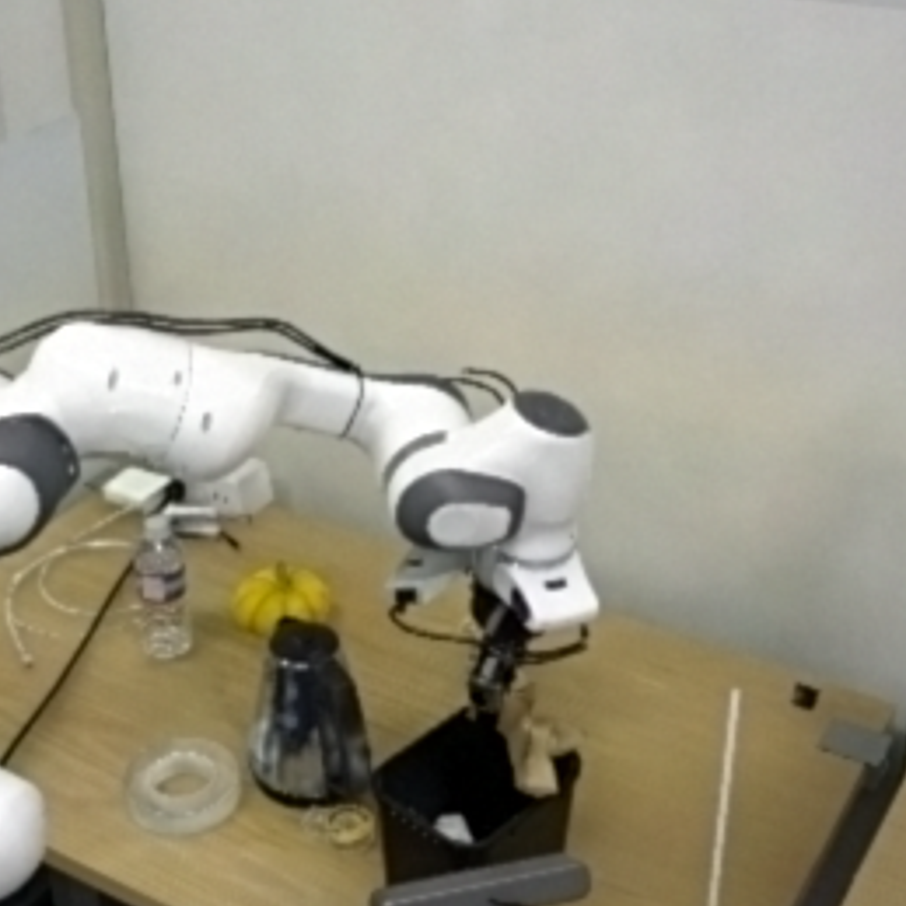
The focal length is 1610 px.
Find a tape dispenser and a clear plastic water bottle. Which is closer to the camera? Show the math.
Tape dispenser: pixel (348, 837), depth ≈ 171.6 cm
Clear plastic water bottle: pixel (155, 589), depth ≈ 198.0 cm
Compare the depths: 171.6 < 198.0
Closer to the camera: tape dispenser
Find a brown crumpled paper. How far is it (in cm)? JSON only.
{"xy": [526, 757], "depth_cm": 149.0}
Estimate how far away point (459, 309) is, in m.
2.084
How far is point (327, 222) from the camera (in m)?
2.144
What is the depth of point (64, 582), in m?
2.195
